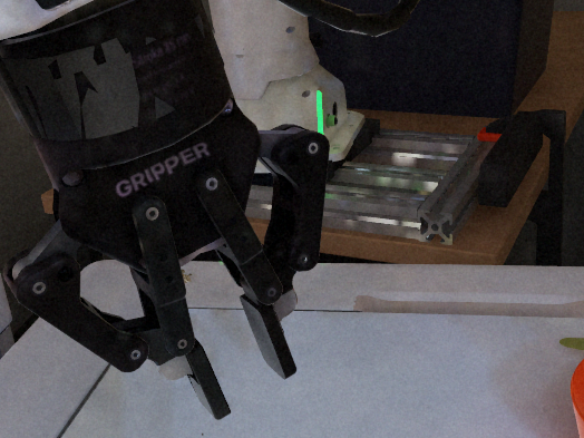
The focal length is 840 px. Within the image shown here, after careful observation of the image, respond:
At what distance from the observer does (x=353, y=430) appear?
0.485 meters

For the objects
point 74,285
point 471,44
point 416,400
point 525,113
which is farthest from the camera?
point 471,44

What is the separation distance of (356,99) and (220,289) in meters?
0.714

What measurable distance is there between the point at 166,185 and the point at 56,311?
60 mm

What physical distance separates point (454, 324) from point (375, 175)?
0.409 meters

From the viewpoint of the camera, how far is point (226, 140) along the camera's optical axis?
324 millimetres

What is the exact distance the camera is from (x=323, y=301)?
2.114ft

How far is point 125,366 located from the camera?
0.325m

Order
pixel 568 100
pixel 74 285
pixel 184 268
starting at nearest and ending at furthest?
pixel 74 285
pixel 184 268
pixel 568 100

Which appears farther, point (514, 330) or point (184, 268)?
point (184, 268)

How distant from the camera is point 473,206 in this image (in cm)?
94.7

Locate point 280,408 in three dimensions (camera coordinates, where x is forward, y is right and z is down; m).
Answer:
(0.513, -0.007, 0.116)

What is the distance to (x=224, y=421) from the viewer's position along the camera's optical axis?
507 millimetres

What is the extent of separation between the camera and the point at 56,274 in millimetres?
303

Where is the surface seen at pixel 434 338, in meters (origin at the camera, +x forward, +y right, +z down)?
(0.575, 0.098, 0.083)

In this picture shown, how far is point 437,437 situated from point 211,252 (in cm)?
61.7

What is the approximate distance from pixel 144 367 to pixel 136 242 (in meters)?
0.281

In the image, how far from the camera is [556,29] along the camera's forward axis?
1.693m

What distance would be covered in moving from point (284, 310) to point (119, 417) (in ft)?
0.707

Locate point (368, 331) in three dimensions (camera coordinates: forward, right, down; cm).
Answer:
(59.2, 5.4, 8.0)

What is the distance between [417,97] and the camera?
1.278 meters

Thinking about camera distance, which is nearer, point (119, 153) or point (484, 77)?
point (119, 153)

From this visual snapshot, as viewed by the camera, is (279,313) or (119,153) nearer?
(119,153)
